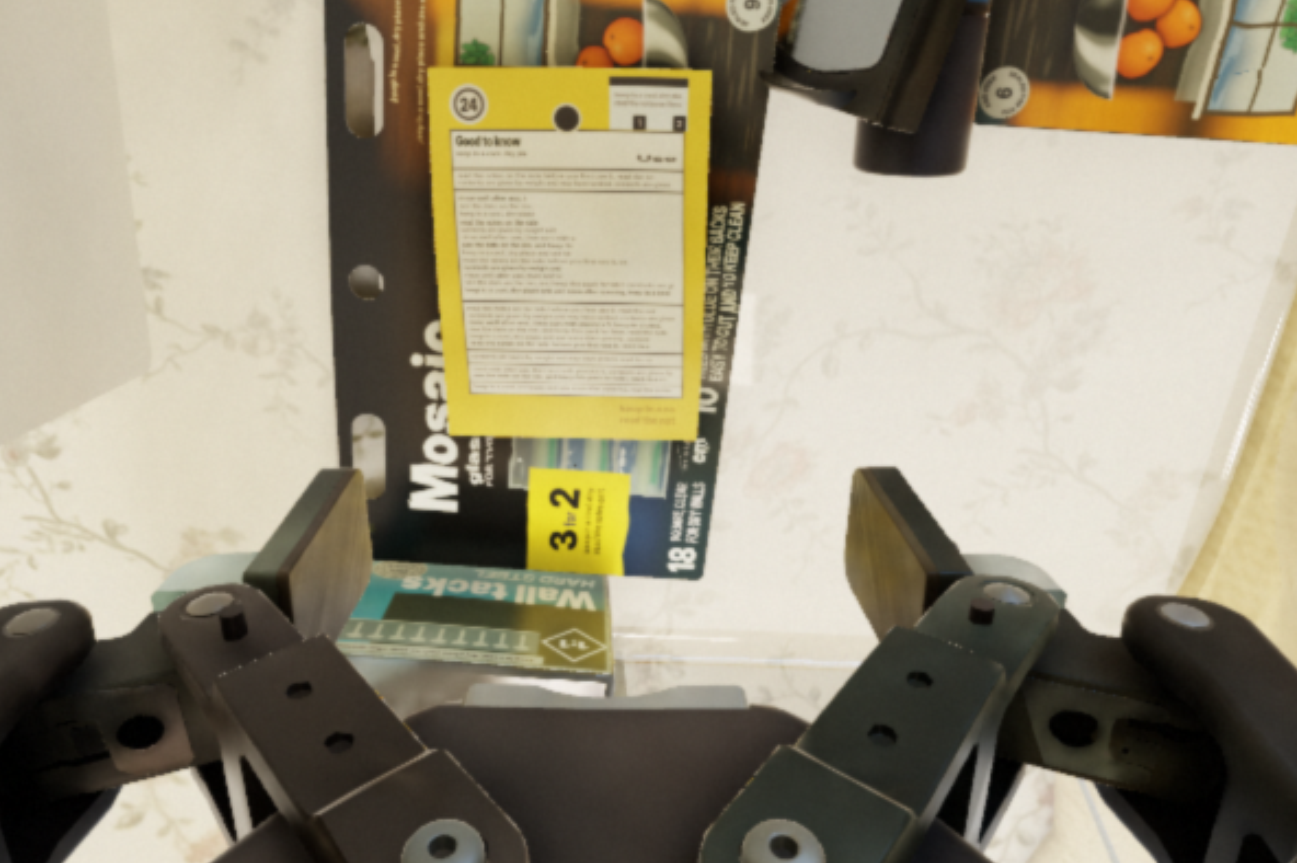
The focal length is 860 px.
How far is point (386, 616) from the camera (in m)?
0.272
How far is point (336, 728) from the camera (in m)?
0.081
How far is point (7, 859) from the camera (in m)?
0.089
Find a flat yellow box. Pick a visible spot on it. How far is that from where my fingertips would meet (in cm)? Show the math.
Where the fingertips would meet: at (609, 481), depth ≈ 16.6 cm
Flat yellow box: at (542, 152), depth ≈ 24.3 cm
Ahead = object depth - fingertip depth = 24.3 - 16.6 = 7.7 cm
Right of the fingertips ≈ -1.9 cm
Down from the fingertips ≈ -8.4 cm
Distance = √(ahead² + right² + down²) = √(7.7² + (-1.9)² + (-8.4)²) = 11.6 cm
